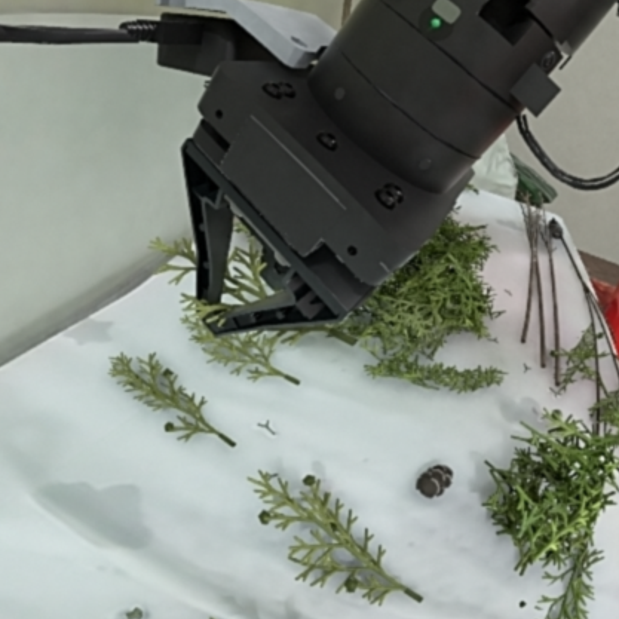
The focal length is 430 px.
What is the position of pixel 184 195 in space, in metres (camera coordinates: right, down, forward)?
(-0.129, -0.118, 0.416)

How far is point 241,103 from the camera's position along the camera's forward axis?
8.7cm

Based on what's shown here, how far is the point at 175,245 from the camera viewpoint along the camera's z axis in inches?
7.61

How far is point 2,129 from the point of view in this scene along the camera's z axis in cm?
19.8

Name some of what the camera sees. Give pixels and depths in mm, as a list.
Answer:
- bushy green sprig (570, 526): 163 mm

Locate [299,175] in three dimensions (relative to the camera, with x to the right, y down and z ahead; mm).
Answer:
(-2, -29, 88)

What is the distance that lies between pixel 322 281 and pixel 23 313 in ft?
0.900

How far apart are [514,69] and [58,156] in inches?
11.37

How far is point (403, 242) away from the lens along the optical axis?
87mm

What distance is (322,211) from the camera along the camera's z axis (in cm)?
9.0

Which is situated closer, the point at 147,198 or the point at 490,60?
the point at 490,60

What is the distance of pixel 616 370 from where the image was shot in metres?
0.341

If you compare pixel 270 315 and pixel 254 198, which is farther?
pixel 270 315

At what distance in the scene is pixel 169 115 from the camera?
34.4cm

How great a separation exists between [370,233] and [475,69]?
47mm

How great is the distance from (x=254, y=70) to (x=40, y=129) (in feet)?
0.718

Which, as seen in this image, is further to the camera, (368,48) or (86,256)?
(86,256)

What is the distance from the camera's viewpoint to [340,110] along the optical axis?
10.0cm
